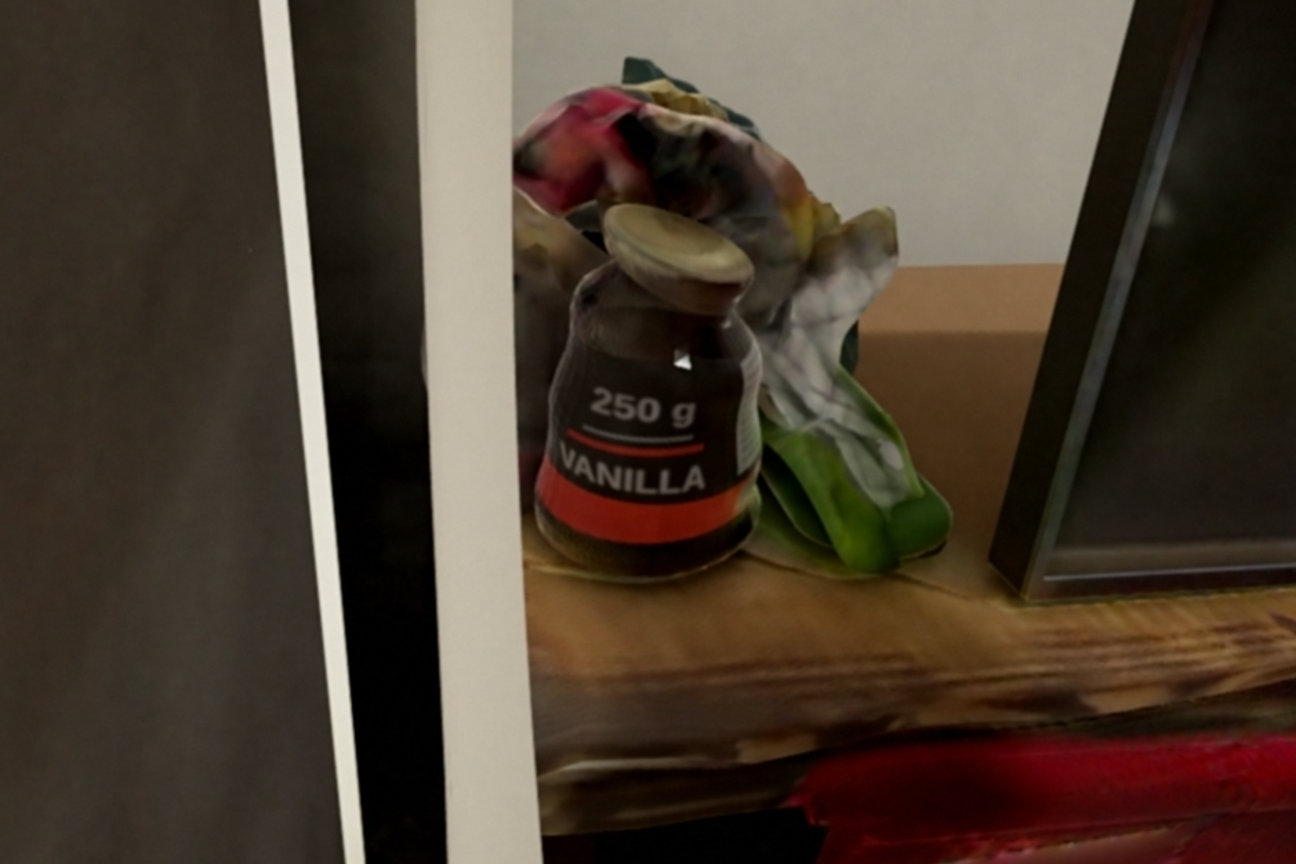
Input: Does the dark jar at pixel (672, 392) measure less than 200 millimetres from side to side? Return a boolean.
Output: true
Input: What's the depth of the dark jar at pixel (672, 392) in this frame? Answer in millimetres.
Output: 314
